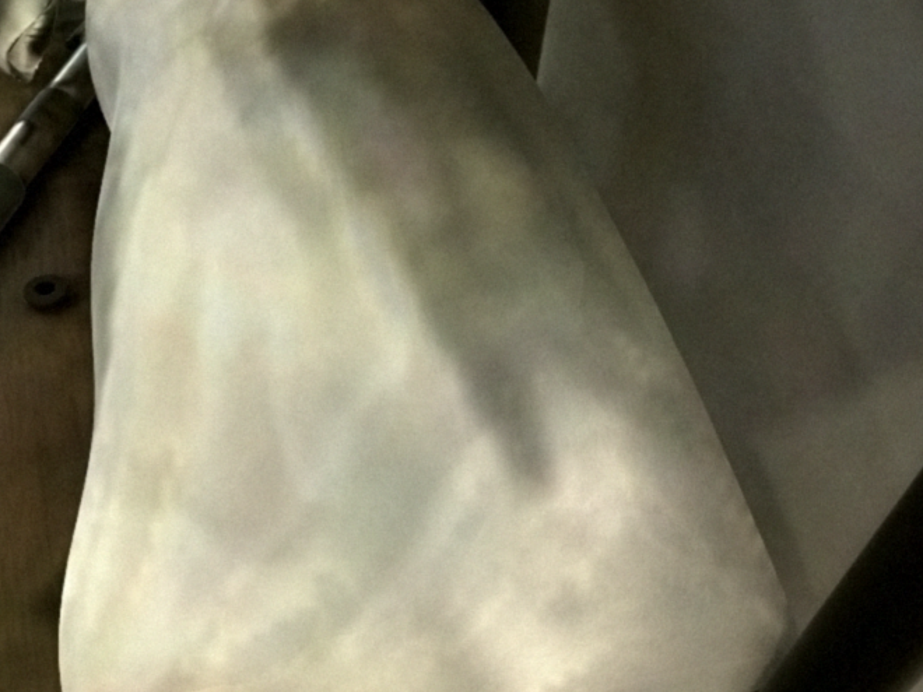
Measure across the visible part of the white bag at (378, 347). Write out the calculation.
Actual size ~ 18.6 cm
Endpoints: (89, 459), (629, 252)
Size in pixels = sqrt((629 - 89)**2 + (459 - 252)**2) = 578 px
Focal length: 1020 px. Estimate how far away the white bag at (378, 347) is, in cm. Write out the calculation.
Distance from the camera = focal length * actual size / size in pixels = 1020 * 18.6 / 578 = 32.8 cm
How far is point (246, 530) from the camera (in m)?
0.288
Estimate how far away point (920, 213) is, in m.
0.385
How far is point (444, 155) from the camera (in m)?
0.317
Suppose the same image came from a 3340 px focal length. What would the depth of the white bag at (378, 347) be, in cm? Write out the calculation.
Distance from the camera = focal length * actual size / size in pixels = 3340 * 18.6 / 578 = 107.5 cm
